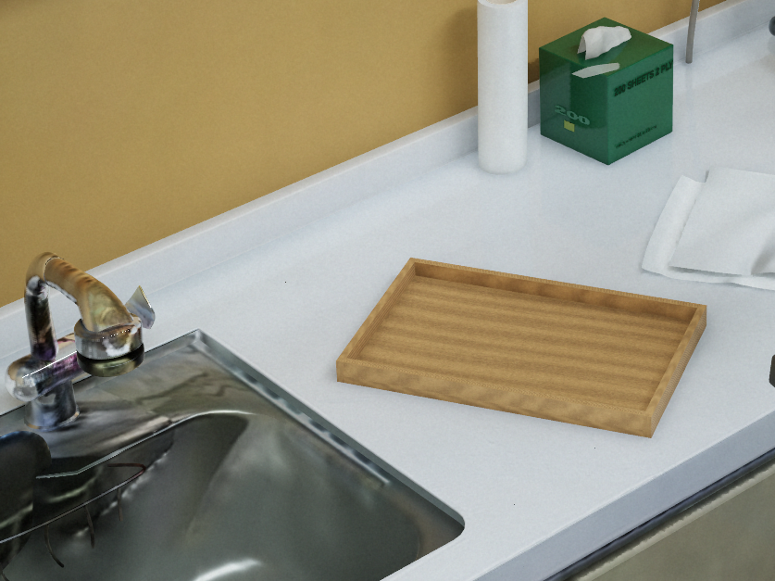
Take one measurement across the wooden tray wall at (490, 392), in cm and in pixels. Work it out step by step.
True size ≈ 31.2 cm
Opposite edges: (343, 366), (643, 420)
Size in pixels = √((643 - 343)² + (420 - 366)²) = 305 px
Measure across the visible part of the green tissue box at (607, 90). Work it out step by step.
True size ≈ 15.8 cm
Opposite edges: (540, 90), (673, 90)
Size in pixels = 673 - 540 = 133 px
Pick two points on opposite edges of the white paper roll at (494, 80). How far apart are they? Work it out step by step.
True size ≈ 5.8 cm
Opposite edges: (477, 80), (527, 80)
Size in pixels = 527 - 477 = 50 px
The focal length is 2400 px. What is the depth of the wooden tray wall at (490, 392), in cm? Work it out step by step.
Depth = focal length × true size / size in pixels = 2400 × 31.2 / 305 = 245.5 cm
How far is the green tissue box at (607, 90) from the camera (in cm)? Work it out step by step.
Depth = focal length × true size / size in pixels = 2400 × 15.8 / 133 = 285.1 cm
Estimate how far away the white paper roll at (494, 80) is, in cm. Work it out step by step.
Depth = focal length × true size / size in pixels = 2400 × 5.8 / 50 = 278.4 cm
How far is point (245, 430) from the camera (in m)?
2.428
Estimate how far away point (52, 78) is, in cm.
242.8
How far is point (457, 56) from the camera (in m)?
2.799
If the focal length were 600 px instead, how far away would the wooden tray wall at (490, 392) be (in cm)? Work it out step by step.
Depth = focal length × true size / size in pixels = 600 × 31.2 / 305 = 61.4 cm
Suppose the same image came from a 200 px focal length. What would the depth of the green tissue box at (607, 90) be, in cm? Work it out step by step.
Depth = focal length × true size / size in pixels = 200 × 15.8 / 133 = 23.8 cm
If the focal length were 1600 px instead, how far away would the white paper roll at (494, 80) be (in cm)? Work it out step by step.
Depth = focal length × true size / size in pixels = 1600 × 5.8 / 50 = 185.6 cm
